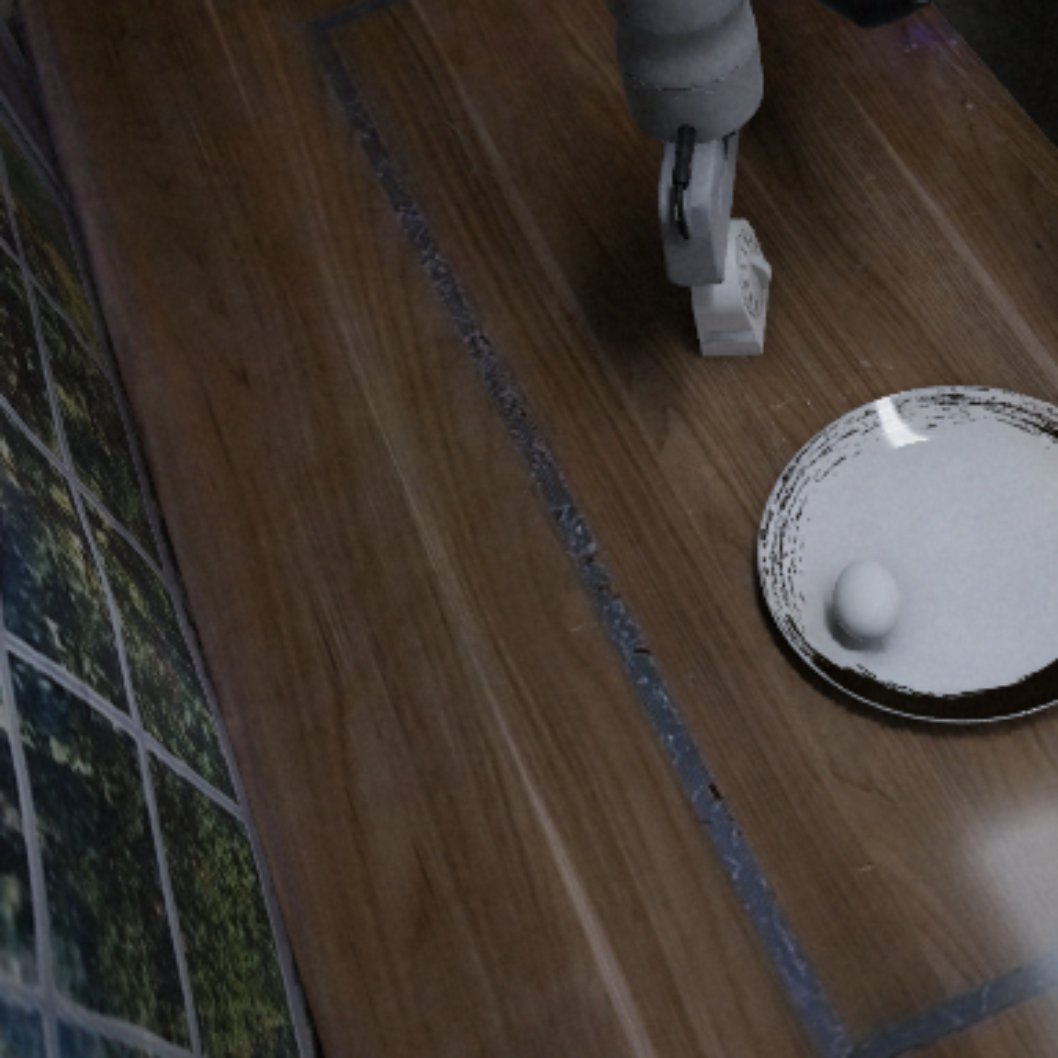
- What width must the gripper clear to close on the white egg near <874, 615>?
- 1.7 inches
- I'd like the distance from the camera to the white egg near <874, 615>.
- 39.8 inches
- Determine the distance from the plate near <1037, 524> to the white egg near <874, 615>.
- 5.7 inches
